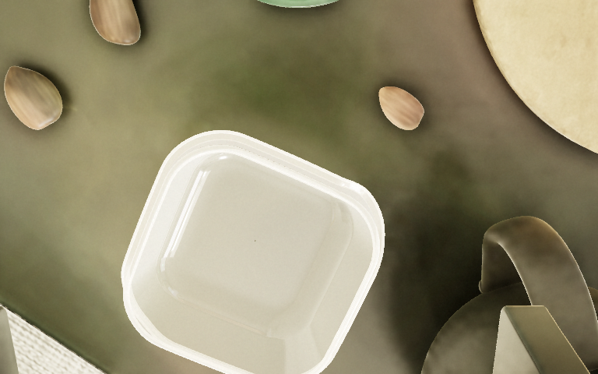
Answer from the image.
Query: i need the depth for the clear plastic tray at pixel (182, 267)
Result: The camera is 28.1 centimetres from the clear plastic tray at pixel (182, 267).
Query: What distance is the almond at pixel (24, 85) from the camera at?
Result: Somewhere near 25.1 centimetres.
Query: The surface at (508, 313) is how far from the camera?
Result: 11.0 centimetres or so.
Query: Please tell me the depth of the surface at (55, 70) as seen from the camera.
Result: Depth: 25.9 centimetres.
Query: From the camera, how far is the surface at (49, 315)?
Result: Roughly 28.8 centimetres from the viewpoint.
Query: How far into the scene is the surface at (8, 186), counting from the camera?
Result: Depth: 27.2 centimetres.
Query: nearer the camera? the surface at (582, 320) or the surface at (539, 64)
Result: The surface at (582, 320) is nearer.
